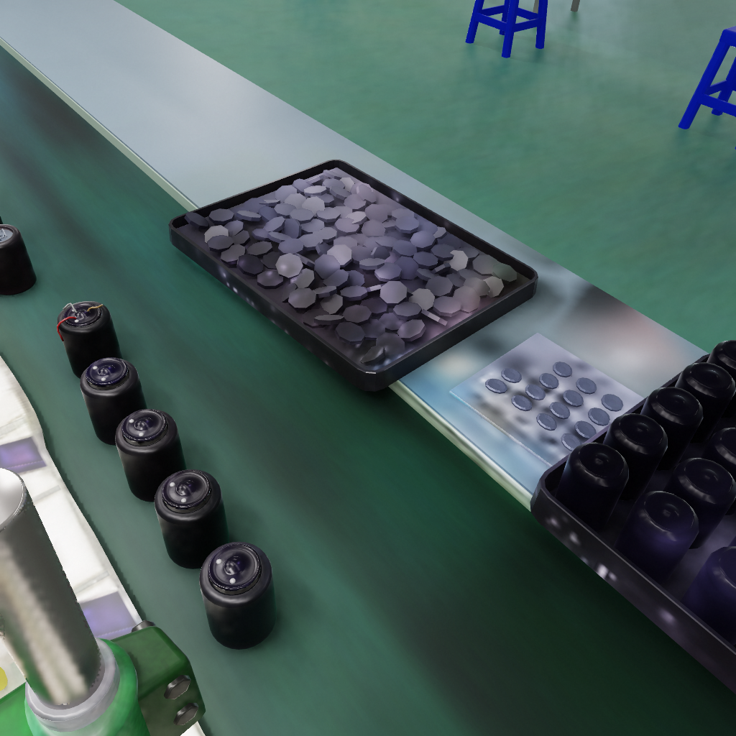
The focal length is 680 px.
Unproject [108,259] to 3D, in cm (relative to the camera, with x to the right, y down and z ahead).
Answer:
(-41.4, -17.4, 109.0)

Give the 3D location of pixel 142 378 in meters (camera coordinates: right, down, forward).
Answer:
(-0.294, 0.014, 0.892)

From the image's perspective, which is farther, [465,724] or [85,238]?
[85,238]

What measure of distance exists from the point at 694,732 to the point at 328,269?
0.702 m

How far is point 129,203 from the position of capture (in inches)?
48.07

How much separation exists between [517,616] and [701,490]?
0.703ft

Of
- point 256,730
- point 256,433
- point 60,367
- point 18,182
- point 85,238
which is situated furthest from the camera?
point 18,182

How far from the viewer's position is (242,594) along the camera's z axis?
1.910ft

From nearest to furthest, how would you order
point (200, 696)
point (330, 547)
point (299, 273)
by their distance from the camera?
point (200, 696), point (330, 547), point (299, 273)

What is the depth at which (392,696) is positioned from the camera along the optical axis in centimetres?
60.7

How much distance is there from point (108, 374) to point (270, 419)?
19.7 cm

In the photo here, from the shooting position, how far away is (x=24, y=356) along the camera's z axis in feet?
2.998

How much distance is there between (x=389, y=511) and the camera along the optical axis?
29.66 inches

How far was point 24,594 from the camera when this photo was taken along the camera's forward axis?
233 mm

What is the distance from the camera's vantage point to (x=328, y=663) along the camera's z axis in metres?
0.627

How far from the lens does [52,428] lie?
823 millimetres

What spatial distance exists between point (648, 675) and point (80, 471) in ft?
2.052

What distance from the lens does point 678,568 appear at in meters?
0.685

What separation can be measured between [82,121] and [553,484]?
1268 millimetres

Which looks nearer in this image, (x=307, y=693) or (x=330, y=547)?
(x=307, y=693)

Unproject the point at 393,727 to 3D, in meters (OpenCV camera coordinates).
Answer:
(0.022, 0.309, 0.588)

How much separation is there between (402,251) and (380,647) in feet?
1.973

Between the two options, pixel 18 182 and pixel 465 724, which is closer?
pixel 465 724
